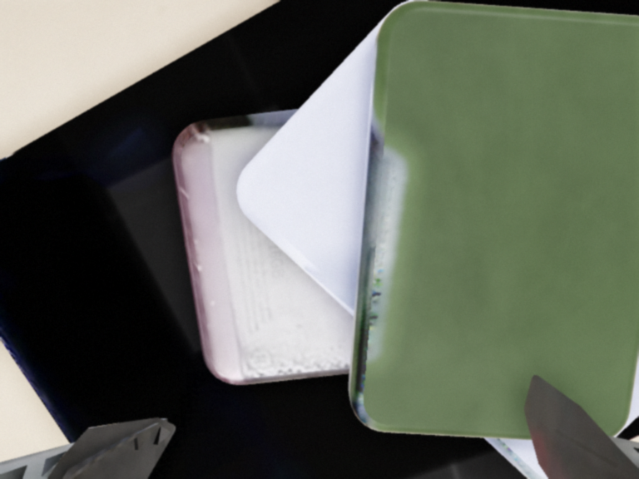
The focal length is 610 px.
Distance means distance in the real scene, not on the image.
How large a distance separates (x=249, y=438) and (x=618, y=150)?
0.392ft

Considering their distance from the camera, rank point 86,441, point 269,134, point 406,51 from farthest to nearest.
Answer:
point 269,134 → point 406,51 → point 86,441

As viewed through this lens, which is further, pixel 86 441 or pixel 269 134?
pixel 269 134

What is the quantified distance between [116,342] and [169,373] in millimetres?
17

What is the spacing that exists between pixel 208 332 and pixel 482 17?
0.326 ft

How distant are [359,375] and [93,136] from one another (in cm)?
9.1

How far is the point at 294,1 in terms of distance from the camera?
153mm

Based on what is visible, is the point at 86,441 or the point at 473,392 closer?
the point at 86,441

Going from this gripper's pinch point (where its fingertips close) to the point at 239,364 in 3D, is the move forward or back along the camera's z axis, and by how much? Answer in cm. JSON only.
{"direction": "forward", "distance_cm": 3.5}

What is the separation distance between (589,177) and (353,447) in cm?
9.6

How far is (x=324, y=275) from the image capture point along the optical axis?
5.71 inches

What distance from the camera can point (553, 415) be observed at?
0.366 ft

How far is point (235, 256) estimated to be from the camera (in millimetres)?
154

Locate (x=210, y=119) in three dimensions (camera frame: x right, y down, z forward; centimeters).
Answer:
(-2.7, -3.0, 15.1)

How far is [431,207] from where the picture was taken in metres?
0.133

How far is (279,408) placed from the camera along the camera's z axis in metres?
0.169

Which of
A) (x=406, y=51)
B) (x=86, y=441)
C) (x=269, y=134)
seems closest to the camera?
(x=86, y=441)

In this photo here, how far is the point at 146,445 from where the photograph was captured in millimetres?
112

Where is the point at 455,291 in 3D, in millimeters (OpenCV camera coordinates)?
(30, 12, 136)

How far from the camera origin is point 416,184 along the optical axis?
0.132 meters

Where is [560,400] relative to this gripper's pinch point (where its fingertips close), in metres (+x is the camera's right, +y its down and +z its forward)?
(0.038, -0.007, -0.016)

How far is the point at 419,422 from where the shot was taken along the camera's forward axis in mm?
140

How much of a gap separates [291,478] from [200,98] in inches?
4.24

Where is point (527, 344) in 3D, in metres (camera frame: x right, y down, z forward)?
(0.047, 0.024, 0.138)

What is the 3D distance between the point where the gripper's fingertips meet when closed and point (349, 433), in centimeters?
5.0

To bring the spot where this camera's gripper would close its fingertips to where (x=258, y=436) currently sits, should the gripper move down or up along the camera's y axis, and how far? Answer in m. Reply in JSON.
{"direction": "down", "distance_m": 0.019}

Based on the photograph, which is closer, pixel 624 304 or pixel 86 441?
pixel 86 441
